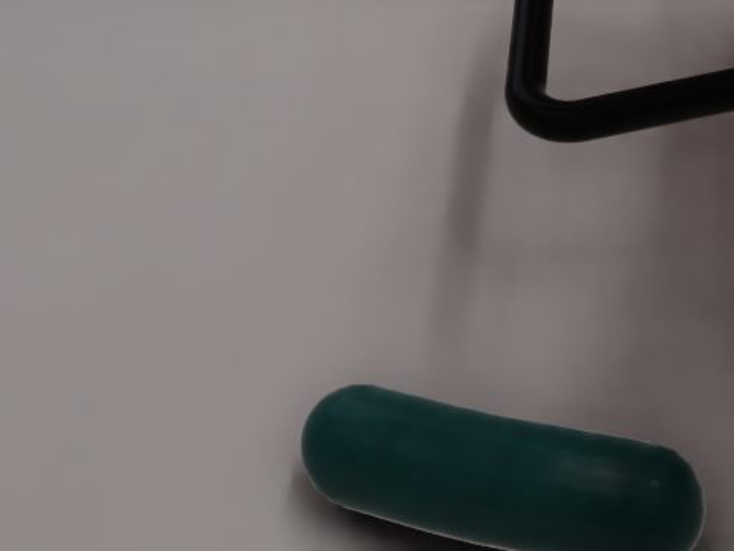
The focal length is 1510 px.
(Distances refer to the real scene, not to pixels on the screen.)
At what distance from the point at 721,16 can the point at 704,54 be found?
1.5 cm

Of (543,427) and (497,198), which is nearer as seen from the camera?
(543,427)

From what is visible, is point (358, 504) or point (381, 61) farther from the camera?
point (381, 61)

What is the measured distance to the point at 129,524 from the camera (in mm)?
293

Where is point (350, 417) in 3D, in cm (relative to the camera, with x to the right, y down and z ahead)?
(-0.3, 2.6, 27.6)

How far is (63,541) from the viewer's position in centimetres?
29.1

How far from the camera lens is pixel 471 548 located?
0.282 m

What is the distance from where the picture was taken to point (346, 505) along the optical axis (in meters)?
0.281

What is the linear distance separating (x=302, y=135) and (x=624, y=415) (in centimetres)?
10.9

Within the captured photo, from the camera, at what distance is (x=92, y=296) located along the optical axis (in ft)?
1.091

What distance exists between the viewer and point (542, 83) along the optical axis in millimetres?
290

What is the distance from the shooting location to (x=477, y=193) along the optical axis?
34.3cm

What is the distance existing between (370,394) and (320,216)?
0.073m

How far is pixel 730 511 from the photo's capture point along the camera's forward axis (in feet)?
0.928

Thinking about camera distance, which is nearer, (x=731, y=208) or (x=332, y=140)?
(x=731, y=208)

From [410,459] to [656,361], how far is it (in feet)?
0.220

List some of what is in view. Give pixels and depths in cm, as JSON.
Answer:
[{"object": "green toy cucumber", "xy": [480, 470], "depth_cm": 26.3}]

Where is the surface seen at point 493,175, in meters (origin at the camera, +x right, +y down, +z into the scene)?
(0.029, -0.023, 0.347)
